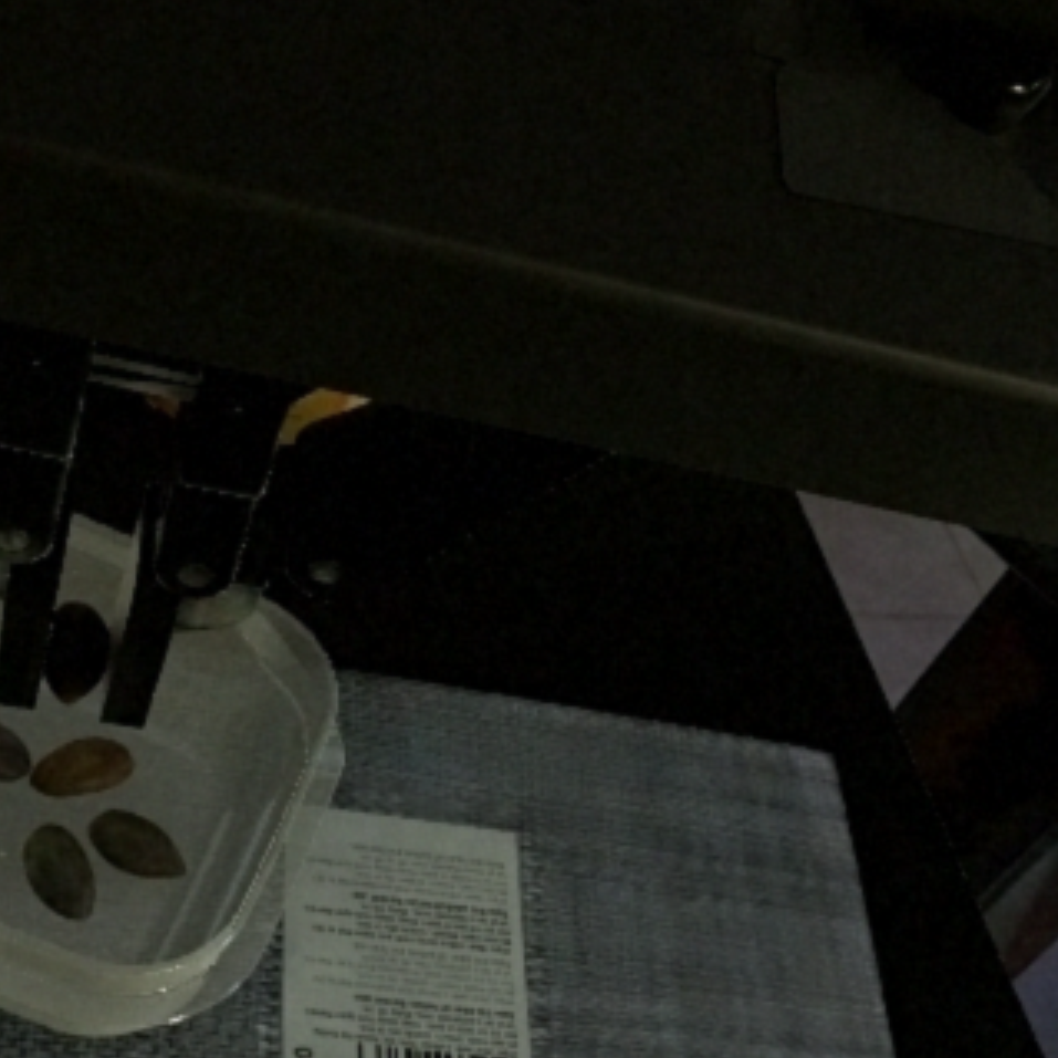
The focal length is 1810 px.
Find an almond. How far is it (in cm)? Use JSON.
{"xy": [58, 877], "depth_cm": 30.2}
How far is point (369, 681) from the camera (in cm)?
36.4
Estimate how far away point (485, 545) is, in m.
0.40
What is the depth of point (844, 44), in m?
0.12
